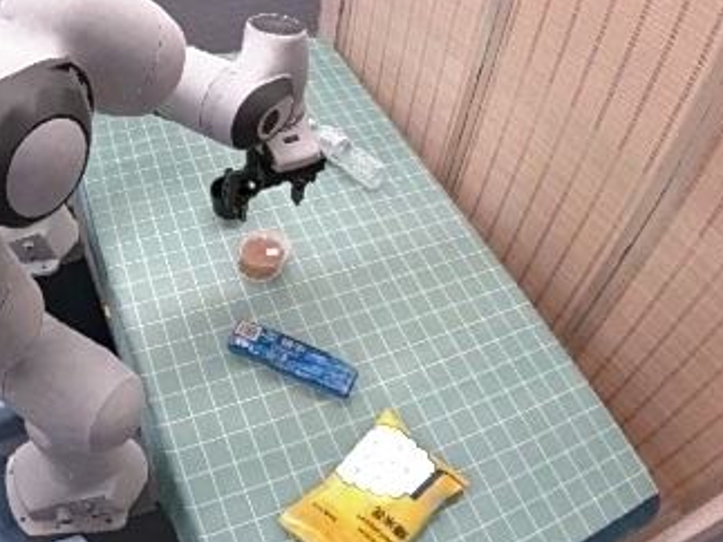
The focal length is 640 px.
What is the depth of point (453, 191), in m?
1.515
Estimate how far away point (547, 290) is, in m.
1.325
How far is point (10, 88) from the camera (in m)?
0.346
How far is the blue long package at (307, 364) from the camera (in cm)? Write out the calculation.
Real size ≈ 21.5 cm
Edge pixels: (230, 332), (353, 384)
Apparent size = √((353 - 230)² + (384 - 332)²) = 134 px
Depth = focal length × real size / apparent size = 640 × 21.5 / 134 = 102.7 cm
